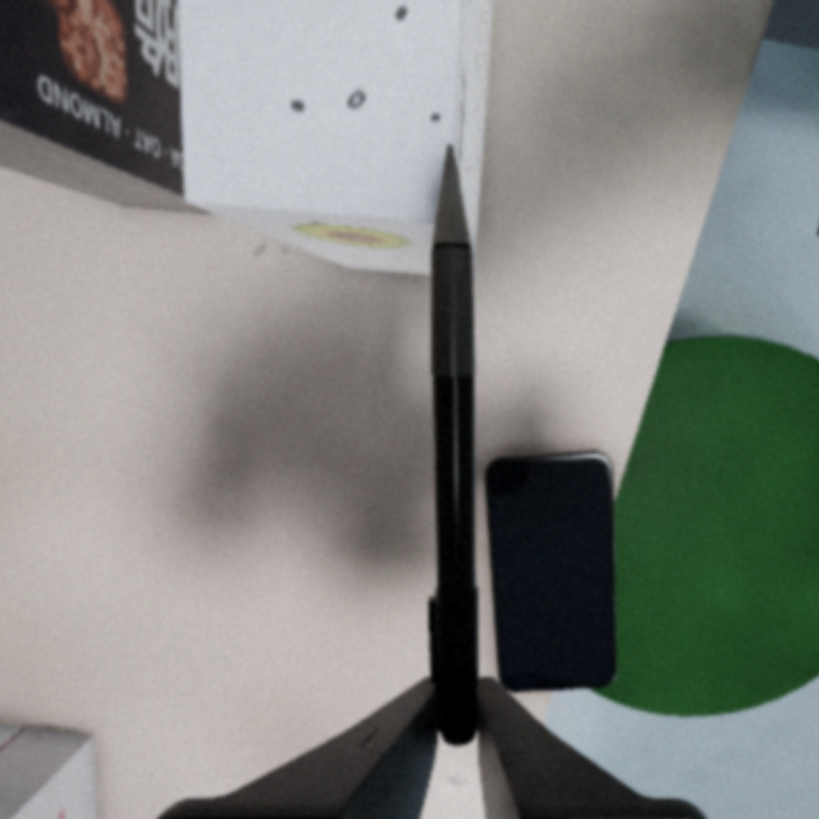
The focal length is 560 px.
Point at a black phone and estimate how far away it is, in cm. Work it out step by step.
Location: (531, 499)
Edges: (492, 573), (615, 569)
Size in the image = sqrt((615 - 492)**2 + (573 - 569)**2) = 123 px
Physical size ~ 7.3 cm
Depth = focal length * physical size / size in the image = 560 * 7.3 / 123 = 33.2 cm
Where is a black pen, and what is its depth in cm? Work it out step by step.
Location: (456, 714)
Edges: (453, 144), (453, 743)
Size in the image = 743 - 144 = 599 px
Physical size ~ 14.1 cm
Depth = focal length * physical size / size in the image = 560 * 14.1 / 599 = 13.2 cm
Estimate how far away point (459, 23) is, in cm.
13.1
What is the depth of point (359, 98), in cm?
13.5
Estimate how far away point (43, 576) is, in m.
0.340
